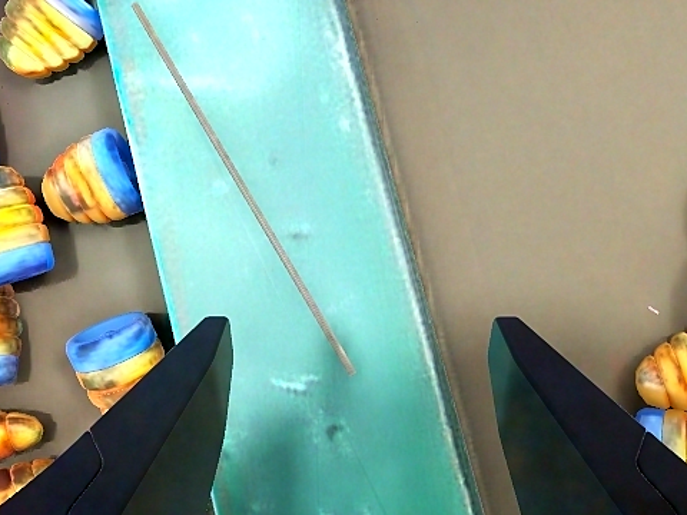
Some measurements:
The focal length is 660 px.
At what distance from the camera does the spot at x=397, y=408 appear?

7.7 inches

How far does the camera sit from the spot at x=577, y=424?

3.4 inches

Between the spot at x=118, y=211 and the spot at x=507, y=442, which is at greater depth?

the spot at x=118, y=211

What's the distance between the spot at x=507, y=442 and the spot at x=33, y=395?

6.6 inches

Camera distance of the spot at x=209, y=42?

8.0 inches

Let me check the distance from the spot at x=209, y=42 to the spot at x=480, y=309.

4.8 inches

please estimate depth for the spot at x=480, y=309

8.6 inches

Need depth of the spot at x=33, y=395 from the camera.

8.5 inches

